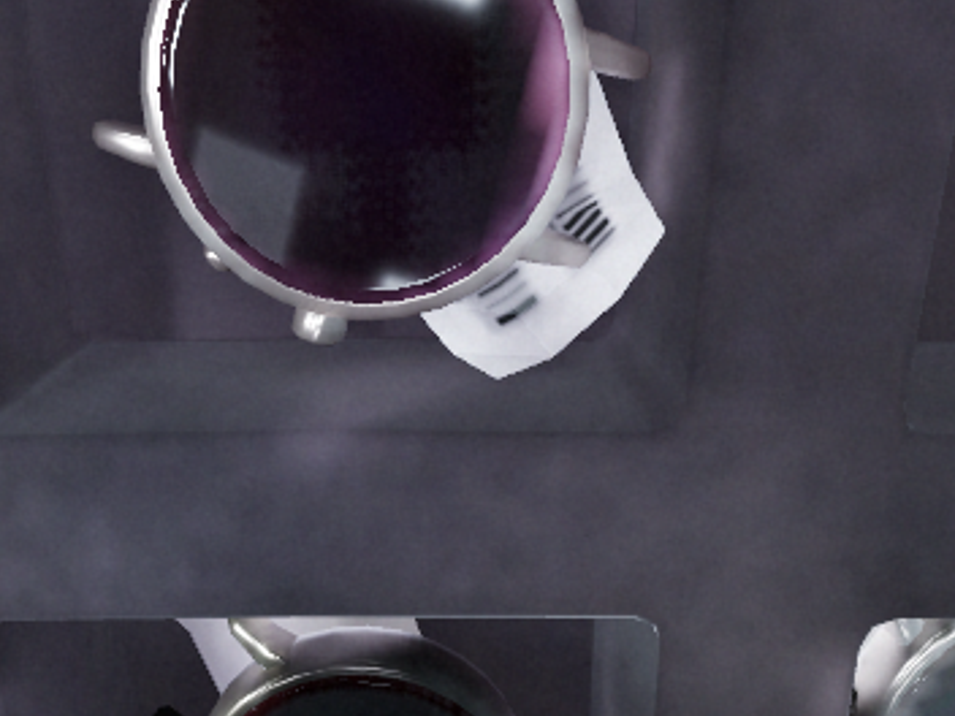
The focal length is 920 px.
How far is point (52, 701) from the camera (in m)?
0.093
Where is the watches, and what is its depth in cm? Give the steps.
Pixel: (394, 80)
Endpoints: (123, 157), (579, 13)
Span in the image = √((579 − 123)² + (157 − 13)²) = 478 px
Physical span ≈ 4.2 cm
Depth = focal length × physical span ÷ span in the image = 920 × 4.2 ÷ 478 = 8.1 cm
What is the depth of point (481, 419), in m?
0.077
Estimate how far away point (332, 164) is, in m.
0.082
